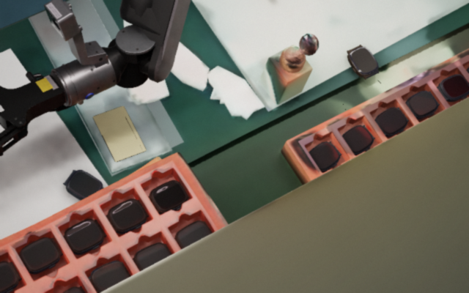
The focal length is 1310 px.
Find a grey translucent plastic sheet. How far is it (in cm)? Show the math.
Pixel: (157, 141)
Opposite edges: (94, 143), (164, 107)
Size in the image = sqrt((164 - 94)**2 + (143 - 107)**2) = 79 px
True size ~ 13.0 cm
Depth = focal length * true size / size in the image = 1310 * 13.0 / 79 = 215.6 cm
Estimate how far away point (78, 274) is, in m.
1.79
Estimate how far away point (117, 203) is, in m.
1.86
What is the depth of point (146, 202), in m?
1.85
